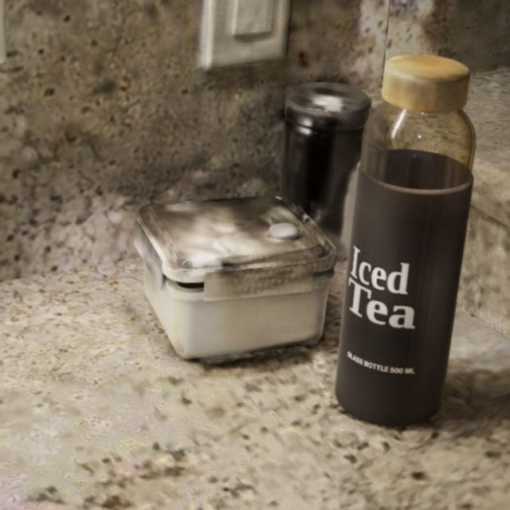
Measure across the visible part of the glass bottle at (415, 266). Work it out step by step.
Physical size ≈ 6.9 cm
Opposite edges: (347, 259), (460, 271)
Apparent size = √((460 - 347)² + (271 - 259)²) = 114 px
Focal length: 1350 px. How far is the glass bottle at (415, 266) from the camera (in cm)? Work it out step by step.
Distance = focal length × physical size / apparent size = 1350 × 6.9 / 114 = 81.7 cm
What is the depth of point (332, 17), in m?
1.062
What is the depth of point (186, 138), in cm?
104.0
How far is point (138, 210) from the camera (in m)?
0.967
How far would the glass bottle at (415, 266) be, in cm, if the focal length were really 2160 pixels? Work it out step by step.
Distance = focal length × physical size / apparent size = 2160 × 6.9 / 114 = 130.7 cm
